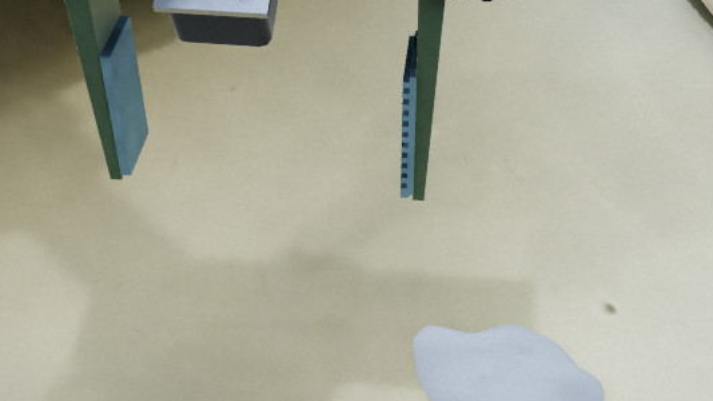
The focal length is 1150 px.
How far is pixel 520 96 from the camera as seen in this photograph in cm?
50.1

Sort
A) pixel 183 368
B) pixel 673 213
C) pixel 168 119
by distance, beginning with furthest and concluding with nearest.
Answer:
1. pixel 168 119
2. pixel 673 213
3. pixel 183 368

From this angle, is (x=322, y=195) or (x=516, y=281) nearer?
(x=516, y=281)

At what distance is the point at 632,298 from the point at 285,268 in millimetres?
133

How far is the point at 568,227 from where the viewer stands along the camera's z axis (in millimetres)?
456

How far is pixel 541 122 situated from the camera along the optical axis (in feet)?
1.61

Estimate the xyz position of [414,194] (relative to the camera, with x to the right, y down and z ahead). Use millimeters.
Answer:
(18, -2, 356)

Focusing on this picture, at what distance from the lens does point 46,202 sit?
473 mm

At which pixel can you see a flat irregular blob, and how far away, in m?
(546,394), 0.390 m

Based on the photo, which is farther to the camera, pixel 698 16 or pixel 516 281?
pixel 698 16

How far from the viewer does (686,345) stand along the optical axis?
421 millimetres

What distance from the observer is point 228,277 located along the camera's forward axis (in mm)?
447

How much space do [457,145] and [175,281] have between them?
13.0cm

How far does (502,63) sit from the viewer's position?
51.4 cm

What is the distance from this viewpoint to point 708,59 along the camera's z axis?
0.51 meters

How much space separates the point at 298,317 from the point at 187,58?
0.15m

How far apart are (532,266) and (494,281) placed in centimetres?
1.6

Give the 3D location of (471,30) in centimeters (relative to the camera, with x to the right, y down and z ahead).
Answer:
(5.3, -7.8, 52.8)
